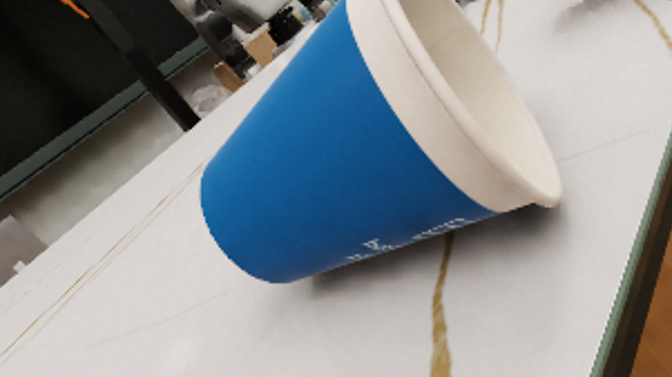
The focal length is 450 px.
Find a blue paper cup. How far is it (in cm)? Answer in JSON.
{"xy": [324, 175], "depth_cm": 11.5}
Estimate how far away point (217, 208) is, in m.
0.144
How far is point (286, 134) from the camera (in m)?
0.120
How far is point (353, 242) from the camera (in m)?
0.128
